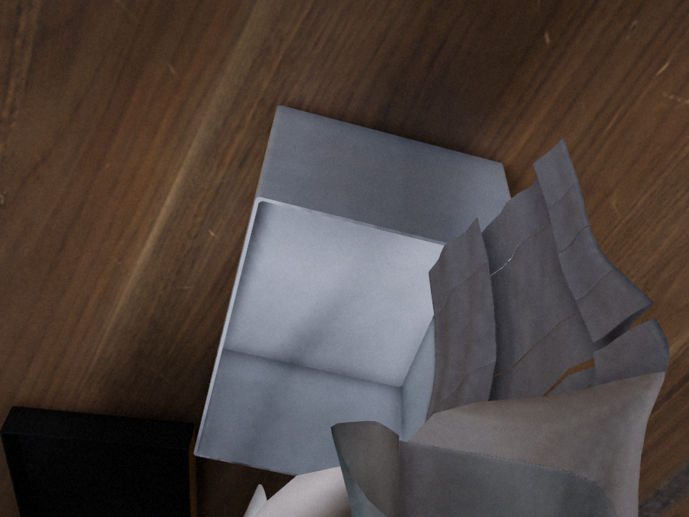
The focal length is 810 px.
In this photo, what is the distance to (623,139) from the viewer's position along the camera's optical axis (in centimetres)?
37.1

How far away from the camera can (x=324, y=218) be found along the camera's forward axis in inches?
15.76

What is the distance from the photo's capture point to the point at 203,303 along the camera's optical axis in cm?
44.0

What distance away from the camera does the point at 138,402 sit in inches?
19.27

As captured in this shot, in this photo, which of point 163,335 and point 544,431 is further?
point 163,335

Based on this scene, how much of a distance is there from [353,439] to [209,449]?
32.3 cm

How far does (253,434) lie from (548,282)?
26.3 cm

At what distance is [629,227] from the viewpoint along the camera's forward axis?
0.400m

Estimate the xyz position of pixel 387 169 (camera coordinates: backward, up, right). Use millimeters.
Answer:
(-346, 38, 18)

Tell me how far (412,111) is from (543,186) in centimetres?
17.6

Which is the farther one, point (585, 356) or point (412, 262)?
point (412, 262)

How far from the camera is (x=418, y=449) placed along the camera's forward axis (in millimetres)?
109

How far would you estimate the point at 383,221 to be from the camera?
31.4cm

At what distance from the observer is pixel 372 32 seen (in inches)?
13.57

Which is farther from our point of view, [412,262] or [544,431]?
[412,262]

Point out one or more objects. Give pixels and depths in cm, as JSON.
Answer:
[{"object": "white tissue", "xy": [480, 417], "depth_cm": 11.5}]

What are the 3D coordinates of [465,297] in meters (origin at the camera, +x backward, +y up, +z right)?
(-0.206, -0.010, 0.031)

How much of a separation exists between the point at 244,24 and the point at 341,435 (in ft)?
0.930
